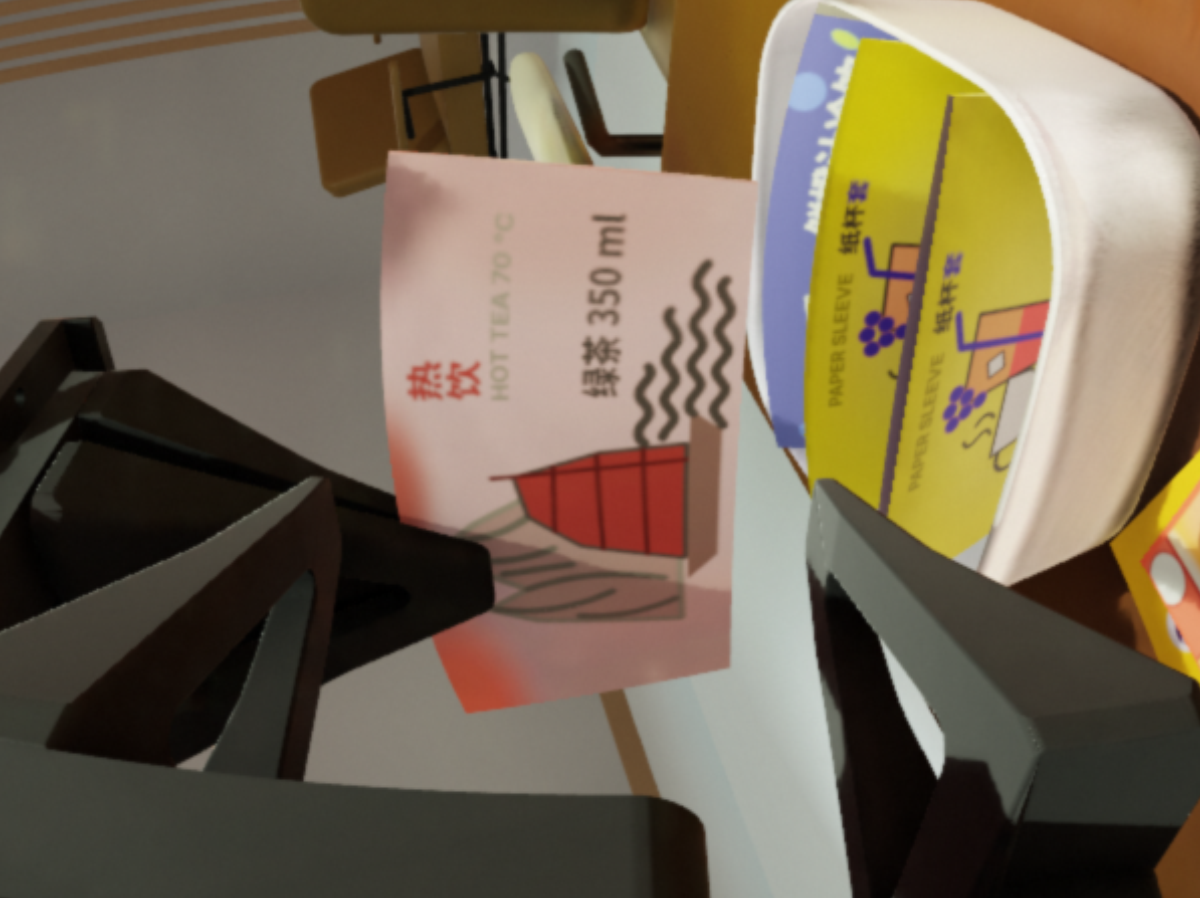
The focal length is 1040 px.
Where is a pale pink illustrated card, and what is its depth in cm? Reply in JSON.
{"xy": [553, 380], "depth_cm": 16.7}
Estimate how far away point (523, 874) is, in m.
0.06
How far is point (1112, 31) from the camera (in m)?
0.20
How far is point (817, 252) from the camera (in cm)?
21.8
